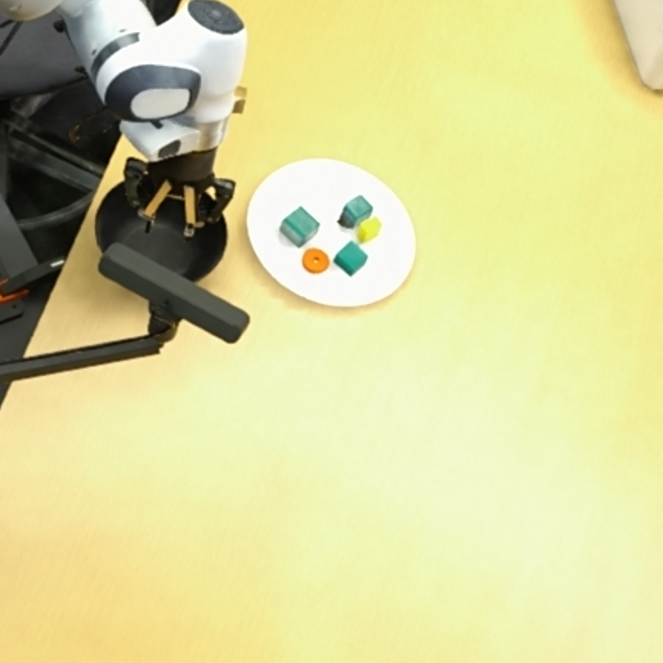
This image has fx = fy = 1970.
**Please determine how far apart the white plate near (385, 263) and the green block near (301, 226) are. I need it in metres.**
My estimate is 0.13m.

**Between the surface at (413, 385) and the surface at (60, 385), how far is it? I need it in metres.**
About 0.45m, straight-line.

**Distance from the surface at (323, 640) to the surface at (191, 496)? I need it in metres.**
They're about 0.24m apart.

**Estimate how far from the lens the green block near (301, 226) is. I need it in metres.**
Somewhere near 2.61m.

**Can you tell if the white plate near (385, 263) is more than 2m away from the camera? Reply YES or NO.**
YES

**Which is closer to where the photo was taken from, the surface at (28, 48) or the surface at (287, 625)?**
The surface at (287, 625) is in front.

**Taking depth into account, what's the distance between the surface at (287, 625) and the surface at (582, 194)? I need it in metres.**
Roughly 0.78m.

